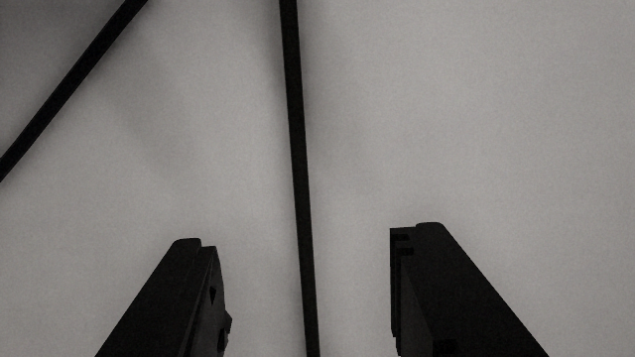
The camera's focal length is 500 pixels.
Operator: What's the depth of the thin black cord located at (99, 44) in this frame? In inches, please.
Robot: The thin black cord located at (99, 44) sits about 3.3 inches away.
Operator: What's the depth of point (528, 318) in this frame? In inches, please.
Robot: Point (528, 318) sits about 4.3 inches away.
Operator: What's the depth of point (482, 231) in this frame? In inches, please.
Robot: Point (482, 231) sits about 4.0 inches away.
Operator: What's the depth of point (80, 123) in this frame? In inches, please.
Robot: Point (80, 123) sits about 3.6 inches away.
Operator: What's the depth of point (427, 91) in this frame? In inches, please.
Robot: Point (427, 91) sits about 3.6 inches away.
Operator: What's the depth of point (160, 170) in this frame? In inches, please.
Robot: Point (160, 170) sits about 3.7 inches away.
